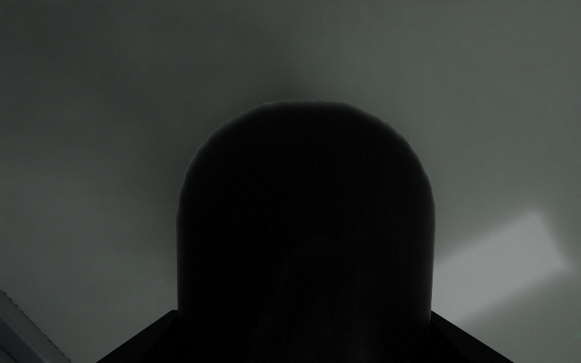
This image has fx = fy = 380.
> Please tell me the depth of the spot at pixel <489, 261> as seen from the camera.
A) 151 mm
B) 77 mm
A) 151 mm
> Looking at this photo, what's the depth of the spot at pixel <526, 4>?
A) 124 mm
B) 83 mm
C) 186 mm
A) 124 mm
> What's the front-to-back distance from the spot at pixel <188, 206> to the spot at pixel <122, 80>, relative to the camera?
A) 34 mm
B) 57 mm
B) 57 mm
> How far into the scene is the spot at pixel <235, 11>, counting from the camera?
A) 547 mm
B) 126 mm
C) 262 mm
B) 126 mm
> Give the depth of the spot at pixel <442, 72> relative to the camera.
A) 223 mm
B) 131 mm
B) 131 mm
